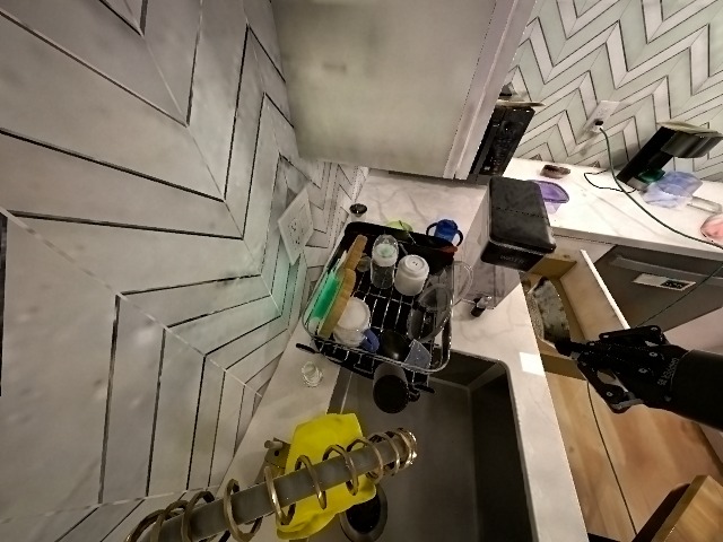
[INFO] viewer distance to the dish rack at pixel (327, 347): 0.58 m.
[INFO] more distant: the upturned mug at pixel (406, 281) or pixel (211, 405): The upturned mug at pixel (406, 281).
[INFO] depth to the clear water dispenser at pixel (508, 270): 0.54 m.
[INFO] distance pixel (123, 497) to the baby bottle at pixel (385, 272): 0.52 m.
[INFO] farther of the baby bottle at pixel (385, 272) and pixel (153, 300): The baby bottle at pixel (385, 272).
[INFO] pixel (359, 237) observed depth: 0.55 m.
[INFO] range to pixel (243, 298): 0.37 m.
